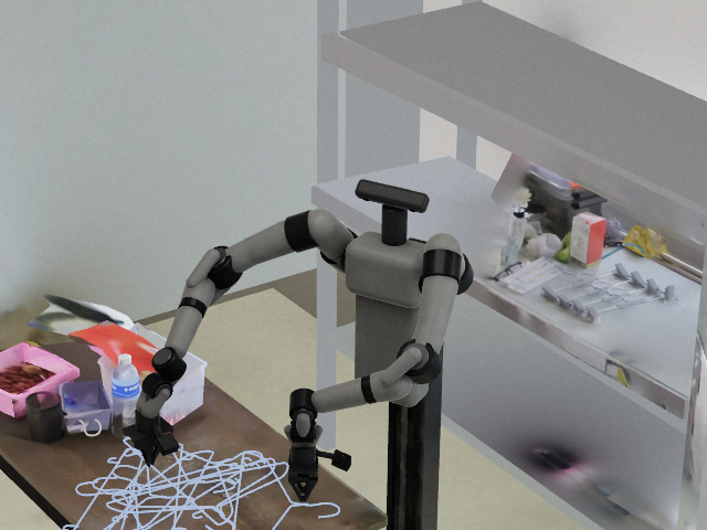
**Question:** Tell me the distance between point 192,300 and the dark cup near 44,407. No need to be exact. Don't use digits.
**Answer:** Two feet

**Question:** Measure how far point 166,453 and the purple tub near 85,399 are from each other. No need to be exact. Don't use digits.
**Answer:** Two feet

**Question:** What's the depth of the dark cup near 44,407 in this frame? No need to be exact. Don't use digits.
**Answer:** Sixteen feet

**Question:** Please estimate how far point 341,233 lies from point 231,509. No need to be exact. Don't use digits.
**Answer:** Two feet

